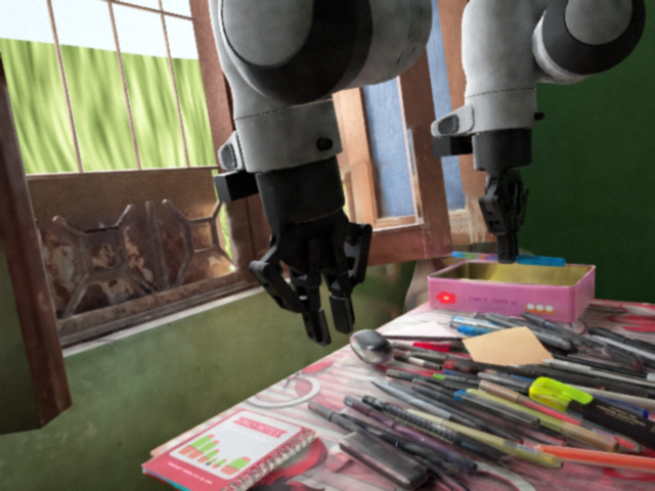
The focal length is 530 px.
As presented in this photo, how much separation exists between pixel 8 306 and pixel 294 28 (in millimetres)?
295

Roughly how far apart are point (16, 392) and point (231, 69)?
0.301 metres

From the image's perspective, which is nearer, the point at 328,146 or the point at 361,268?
the point at 328,146

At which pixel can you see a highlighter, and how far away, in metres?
(641, 436), 0.409 metres

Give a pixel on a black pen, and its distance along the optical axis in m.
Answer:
[486,426], 0.453 m

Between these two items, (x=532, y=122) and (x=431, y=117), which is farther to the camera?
(x=431, y=117)

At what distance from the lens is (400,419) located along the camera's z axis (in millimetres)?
475

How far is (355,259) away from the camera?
0.520m

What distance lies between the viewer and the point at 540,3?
647 millimetres

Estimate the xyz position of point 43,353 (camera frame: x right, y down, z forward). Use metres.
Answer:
(-0.223, 0.085, 0.416)

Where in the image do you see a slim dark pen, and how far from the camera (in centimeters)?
[413, 434], 44.8 centimeters

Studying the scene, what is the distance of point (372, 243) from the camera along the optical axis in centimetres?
102.4

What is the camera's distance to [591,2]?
0.537m

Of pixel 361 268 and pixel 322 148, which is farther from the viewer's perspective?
pixel 361 268

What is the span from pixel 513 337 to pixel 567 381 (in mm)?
109

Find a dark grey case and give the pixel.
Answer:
[387, 466]

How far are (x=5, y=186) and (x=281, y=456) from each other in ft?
0.987

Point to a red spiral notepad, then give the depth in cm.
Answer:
(245, 452), 44.2 cm

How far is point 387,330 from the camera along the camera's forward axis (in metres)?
0.738

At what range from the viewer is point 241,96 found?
0.436 m

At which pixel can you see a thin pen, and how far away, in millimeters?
[520, 401], 474 millimeters

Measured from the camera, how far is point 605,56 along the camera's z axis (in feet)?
1.813

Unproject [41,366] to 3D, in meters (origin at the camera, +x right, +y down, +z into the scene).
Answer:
(-0.223, 0.094, 0.413)
